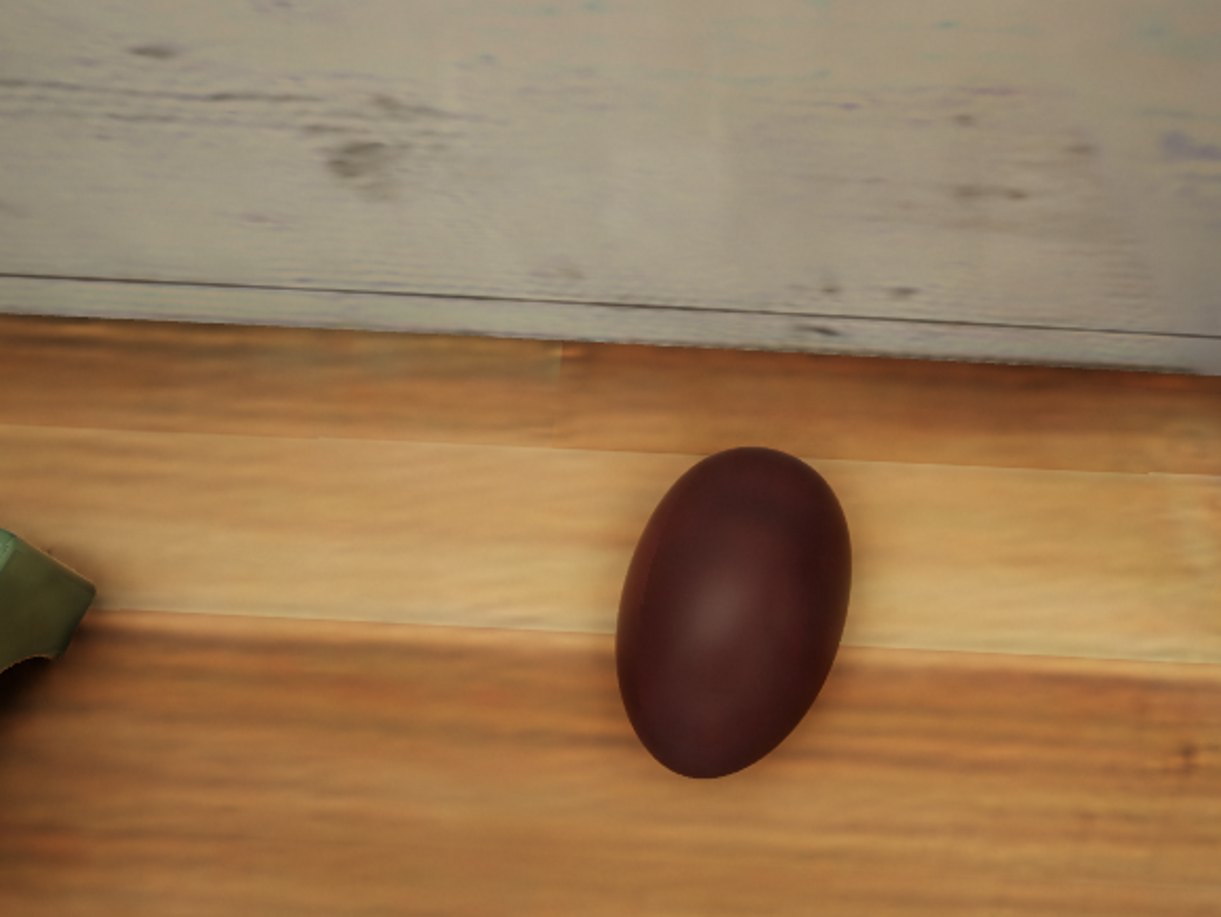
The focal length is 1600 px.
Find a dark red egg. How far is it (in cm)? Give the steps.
Pixel: (764, 641)
Opposite edges: (685, 776), (778, 451)
Size in the image = sqrt((778 - 685)^2 + (776 - 451)^2) = 338 px
Real size ≈ 4.8 cm
Distance from the camera = focal length * real size / size in the image = 1600 * 4.8 / 338 = 22.7 cm
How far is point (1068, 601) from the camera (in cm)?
23.4
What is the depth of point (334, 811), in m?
0.225
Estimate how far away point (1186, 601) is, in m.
0.234
